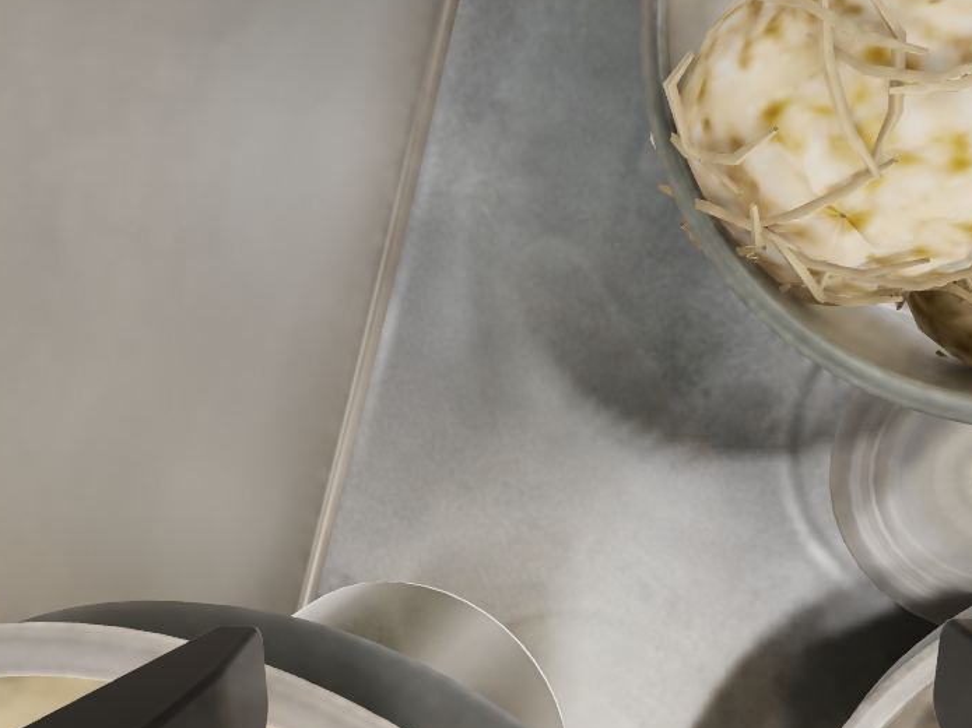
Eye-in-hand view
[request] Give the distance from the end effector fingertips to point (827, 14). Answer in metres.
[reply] ~0.144 metres.
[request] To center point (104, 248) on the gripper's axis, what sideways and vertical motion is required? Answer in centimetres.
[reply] 11.0 centimetres left, 1.8 centimetres up.
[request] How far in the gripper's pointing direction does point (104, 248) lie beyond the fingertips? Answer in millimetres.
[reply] ~177 millimetres.
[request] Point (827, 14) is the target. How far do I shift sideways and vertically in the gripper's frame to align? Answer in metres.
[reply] 0.048 metres right, 0.068 metres up.
